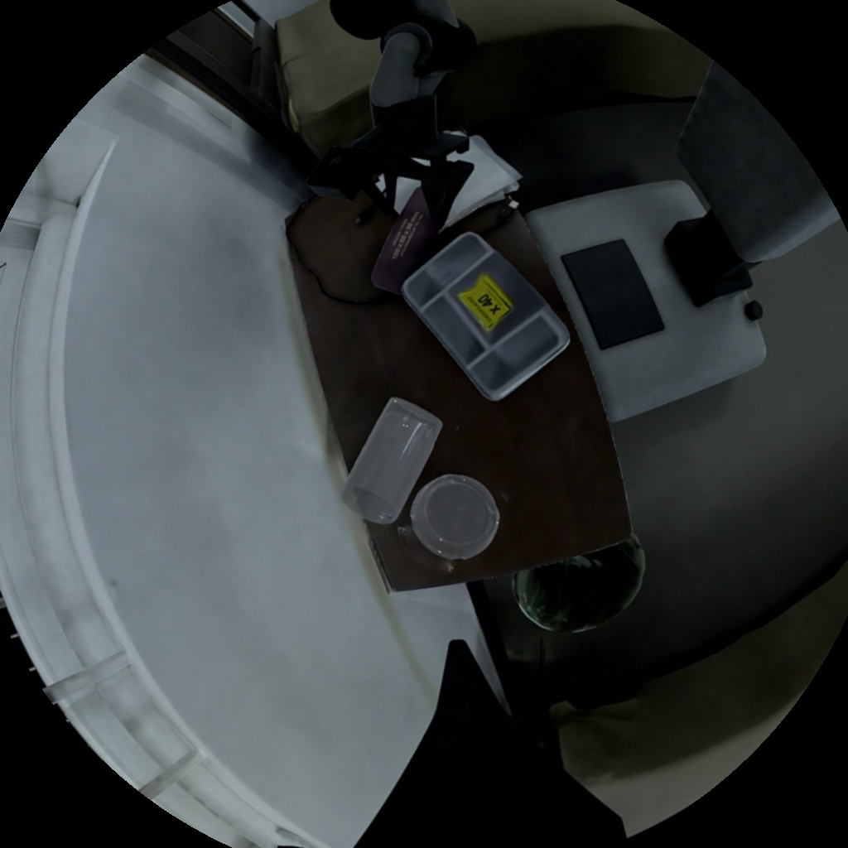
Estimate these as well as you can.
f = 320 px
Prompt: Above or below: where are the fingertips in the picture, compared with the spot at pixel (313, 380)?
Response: Below.

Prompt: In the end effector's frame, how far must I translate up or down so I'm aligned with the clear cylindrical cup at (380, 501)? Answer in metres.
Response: Down by 0.075 metres.

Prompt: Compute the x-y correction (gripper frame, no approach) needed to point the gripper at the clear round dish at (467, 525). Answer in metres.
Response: Right by 0.039 metres / down by 0.121 metres.

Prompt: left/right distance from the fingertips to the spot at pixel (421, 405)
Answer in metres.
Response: Left by 0.014 metres.

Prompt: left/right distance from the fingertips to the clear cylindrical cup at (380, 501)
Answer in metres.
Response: Left by 0.055 metres.

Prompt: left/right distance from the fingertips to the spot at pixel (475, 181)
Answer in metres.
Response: Right by 0.053 metres.

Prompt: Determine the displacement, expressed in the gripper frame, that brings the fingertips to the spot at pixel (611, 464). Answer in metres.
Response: Right by 0.193 metres / down by 0.039 metres / forward by 0.216 metres.

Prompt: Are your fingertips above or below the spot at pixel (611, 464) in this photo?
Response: Below.

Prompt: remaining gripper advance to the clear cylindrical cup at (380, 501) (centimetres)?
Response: 21.7 centimetres.

